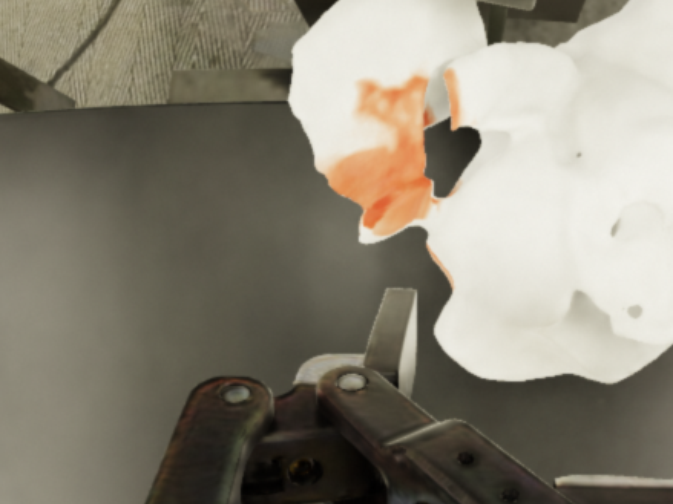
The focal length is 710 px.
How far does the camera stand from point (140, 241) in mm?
242

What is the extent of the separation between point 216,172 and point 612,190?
137mm

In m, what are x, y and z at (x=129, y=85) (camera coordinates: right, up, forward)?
(-0.321, 0.253, 1.040)

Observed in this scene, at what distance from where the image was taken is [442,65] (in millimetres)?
177

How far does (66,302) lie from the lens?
0.25 metres

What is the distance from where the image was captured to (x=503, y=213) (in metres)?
0.16

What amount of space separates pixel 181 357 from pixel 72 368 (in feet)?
0.14

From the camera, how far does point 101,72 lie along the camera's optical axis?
1052mm

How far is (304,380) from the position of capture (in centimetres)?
12.5

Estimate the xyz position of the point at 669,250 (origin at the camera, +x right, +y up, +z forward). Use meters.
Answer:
(0.076, 0.001, 0.150)

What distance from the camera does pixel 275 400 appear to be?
4.69 inches

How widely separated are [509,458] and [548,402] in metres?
0.13

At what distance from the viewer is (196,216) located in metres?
0.24

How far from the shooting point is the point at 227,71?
2.941ft

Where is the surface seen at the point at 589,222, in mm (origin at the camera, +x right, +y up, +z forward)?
(56, 7, 150)
